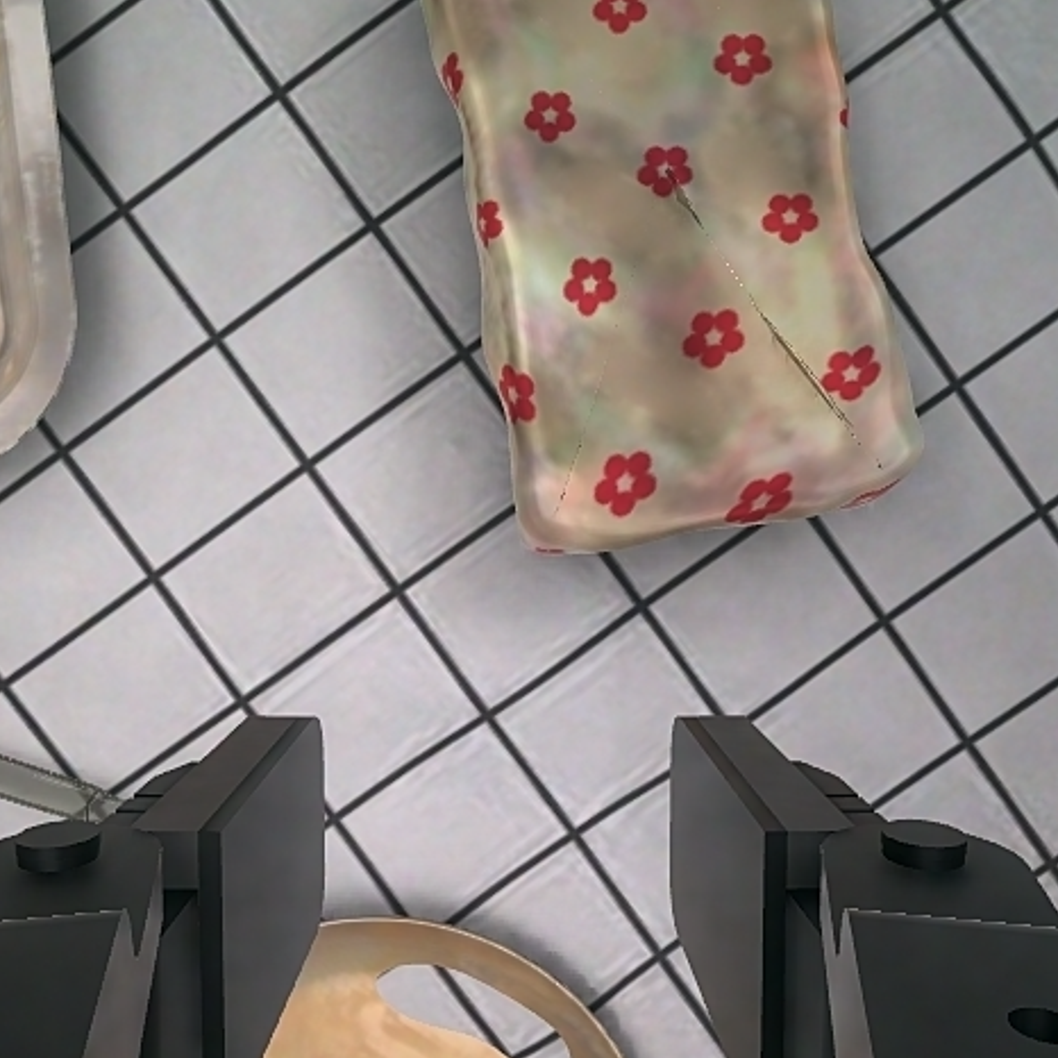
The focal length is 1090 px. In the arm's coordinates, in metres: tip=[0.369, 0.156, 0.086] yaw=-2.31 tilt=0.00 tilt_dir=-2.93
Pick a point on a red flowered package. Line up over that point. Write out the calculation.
Red flowered package: pixel (580, 94)
Going straight down, the gripper lands at: (501, 605)
Offset right in the picture ≈ 0.017 m
Offset up in the picture ≈ 0.112 m
Picture right, in the arm's axes = (cos(yaw), sin(yaw)) = (cos(-2.31), sin(-2.31)) = (-0.674, -0.739)
Picture up, in the arm's axes = (-sin(yaw), cos(yaw)) = (0.739, -0.674)
Move = offset right · picture right + offset up · picture up = 0.017 · (-0.674, -0.739) + 0.112 · (0.739, -0.674) = (0.071, -0.088) m
New position = tip + move = (0.369, 0.156) + (0.071, -0.088) = (0.440, 0.068) m
Length of the move = √(0.071² + (-0.088)²) = 0.113 m
Already lined up (within 0.02 m)? 0.113 ≥ 0.02, so no
